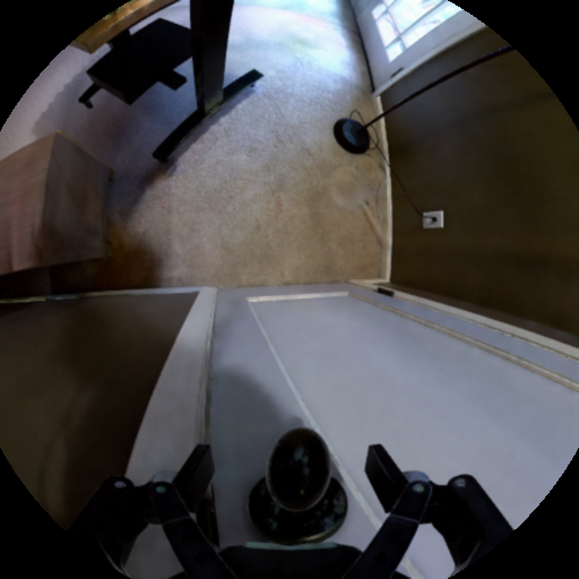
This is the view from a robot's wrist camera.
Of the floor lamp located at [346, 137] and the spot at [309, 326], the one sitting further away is the floor lamp located at [346, 137].
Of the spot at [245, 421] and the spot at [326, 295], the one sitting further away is the spot at [326, 295].
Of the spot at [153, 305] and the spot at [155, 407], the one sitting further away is the spot at [153, 305].
